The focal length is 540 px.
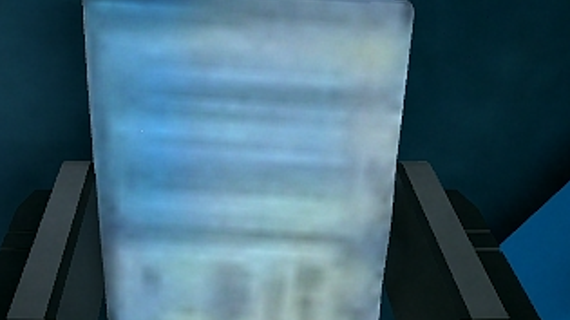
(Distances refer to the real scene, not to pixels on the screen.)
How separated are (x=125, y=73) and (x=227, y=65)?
0.056ft

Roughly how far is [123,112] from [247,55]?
0.076ft

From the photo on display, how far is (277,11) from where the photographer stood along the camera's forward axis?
0.288ft

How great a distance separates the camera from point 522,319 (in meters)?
0.081

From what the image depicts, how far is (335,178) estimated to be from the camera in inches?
3.86

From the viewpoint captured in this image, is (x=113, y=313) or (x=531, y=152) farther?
(x=531, y=152)

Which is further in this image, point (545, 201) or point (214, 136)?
point (545, 201)

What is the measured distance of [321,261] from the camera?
103mm

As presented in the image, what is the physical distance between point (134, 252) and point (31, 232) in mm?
19

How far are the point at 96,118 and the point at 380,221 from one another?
0.178 feet

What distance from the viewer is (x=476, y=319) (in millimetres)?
76

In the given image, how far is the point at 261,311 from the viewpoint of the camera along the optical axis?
0.343 feet

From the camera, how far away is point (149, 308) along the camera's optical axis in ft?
0.333

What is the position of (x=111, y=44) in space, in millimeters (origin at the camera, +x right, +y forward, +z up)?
(-29, 86, 19)

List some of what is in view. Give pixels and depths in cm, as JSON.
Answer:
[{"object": "flat pack", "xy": [198, 172], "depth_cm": 9.4}]

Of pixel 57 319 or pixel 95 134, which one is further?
pixel 95 134

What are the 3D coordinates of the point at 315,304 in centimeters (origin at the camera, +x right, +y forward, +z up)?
(0.6, 10.6, -2.8)

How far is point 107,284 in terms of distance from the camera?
9.9 centimetres
